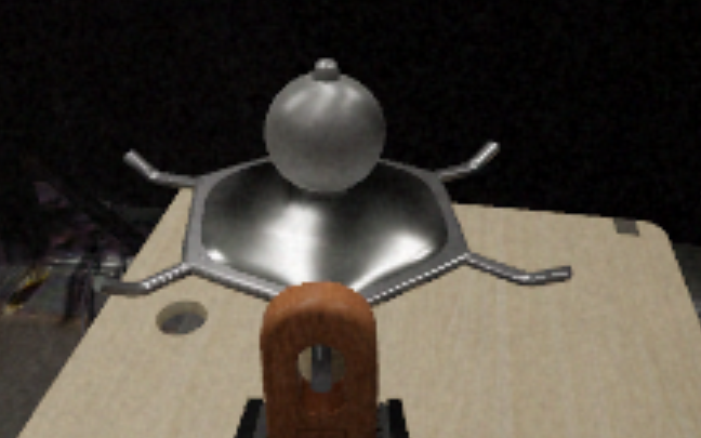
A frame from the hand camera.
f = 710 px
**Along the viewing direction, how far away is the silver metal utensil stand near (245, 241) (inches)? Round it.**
7 in.

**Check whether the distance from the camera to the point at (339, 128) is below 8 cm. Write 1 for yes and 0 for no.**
0

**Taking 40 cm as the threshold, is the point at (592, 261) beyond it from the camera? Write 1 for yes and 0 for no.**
1

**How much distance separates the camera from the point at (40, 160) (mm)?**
1747 mm.

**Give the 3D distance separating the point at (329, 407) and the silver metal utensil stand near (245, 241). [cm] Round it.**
5 cm.

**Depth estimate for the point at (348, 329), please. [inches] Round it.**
6 in.

